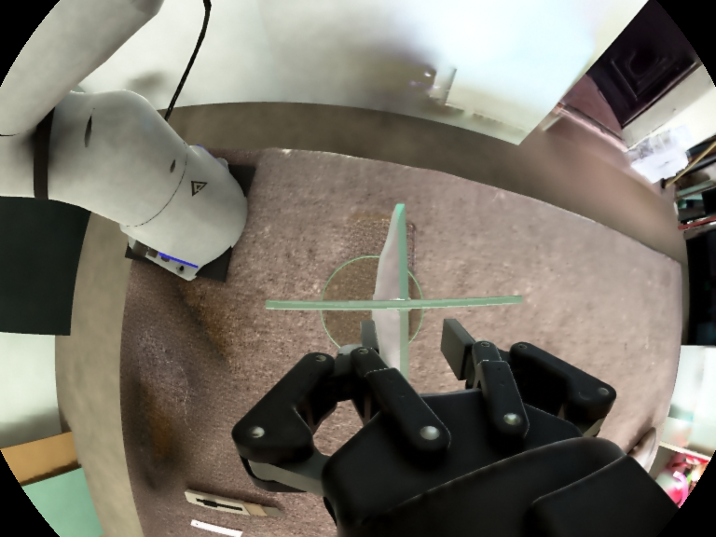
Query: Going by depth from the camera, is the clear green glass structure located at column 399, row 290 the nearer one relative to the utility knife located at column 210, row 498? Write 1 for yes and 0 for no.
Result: 1
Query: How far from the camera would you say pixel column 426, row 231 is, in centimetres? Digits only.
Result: 36
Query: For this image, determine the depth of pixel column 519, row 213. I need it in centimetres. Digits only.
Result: 37
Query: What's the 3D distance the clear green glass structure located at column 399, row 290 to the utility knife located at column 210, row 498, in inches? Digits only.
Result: 18
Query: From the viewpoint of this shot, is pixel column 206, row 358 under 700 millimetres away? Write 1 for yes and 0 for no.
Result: 1
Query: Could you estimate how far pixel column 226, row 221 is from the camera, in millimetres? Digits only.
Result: 316
